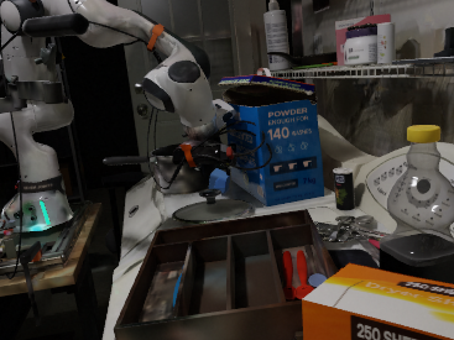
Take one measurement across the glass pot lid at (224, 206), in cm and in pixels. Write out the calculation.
Physical span ≈ 16.9 cm
Edges: (185, 206), (252, 206)
Apparent span = 252 - 185 = 67 px
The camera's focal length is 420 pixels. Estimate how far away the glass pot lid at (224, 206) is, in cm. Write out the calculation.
Distance = focal length × physical span / apparent span = 420 × 16.9 / 67 = 105.9 cm
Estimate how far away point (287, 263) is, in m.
0.667
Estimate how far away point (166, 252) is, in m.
0.742
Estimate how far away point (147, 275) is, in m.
0.680
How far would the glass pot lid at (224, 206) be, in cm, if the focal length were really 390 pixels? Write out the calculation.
Distance = focal length × physical span / apparent span = 390 × 16.9 / 67 = 98.4 cm
